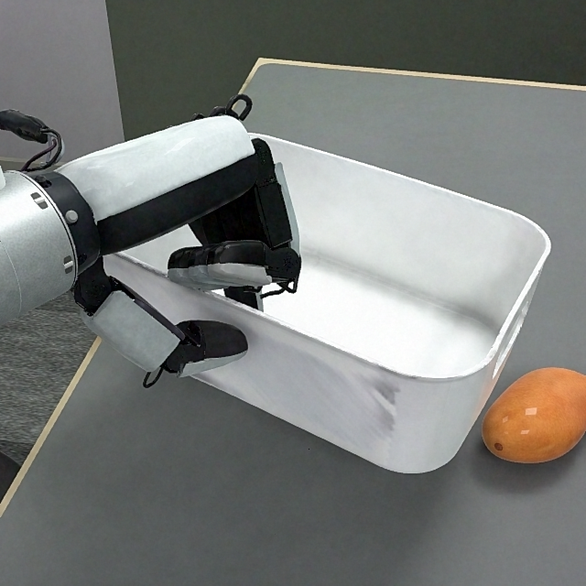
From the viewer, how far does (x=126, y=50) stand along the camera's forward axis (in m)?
1.543

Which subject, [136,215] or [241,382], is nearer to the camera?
[136,215]

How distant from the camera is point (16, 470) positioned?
4.048 ft

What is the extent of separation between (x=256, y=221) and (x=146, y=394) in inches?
12.11

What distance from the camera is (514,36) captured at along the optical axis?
1446 millimetres

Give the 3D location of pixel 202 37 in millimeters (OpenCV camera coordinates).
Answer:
(-189, -537, 1508)

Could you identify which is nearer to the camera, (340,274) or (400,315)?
(400,315)

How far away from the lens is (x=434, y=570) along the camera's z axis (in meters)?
0.497

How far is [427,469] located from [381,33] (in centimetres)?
121.8

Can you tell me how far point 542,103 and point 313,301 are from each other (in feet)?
2.257

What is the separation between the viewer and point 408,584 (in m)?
0.488

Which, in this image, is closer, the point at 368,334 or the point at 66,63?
the point at 368,334

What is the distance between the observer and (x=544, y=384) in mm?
560

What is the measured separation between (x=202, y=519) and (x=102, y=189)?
300 mm

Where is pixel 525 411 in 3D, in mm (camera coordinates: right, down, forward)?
(173, 89, 537)

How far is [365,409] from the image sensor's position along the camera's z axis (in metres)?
0.411

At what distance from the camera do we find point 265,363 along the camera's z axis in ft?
1.431
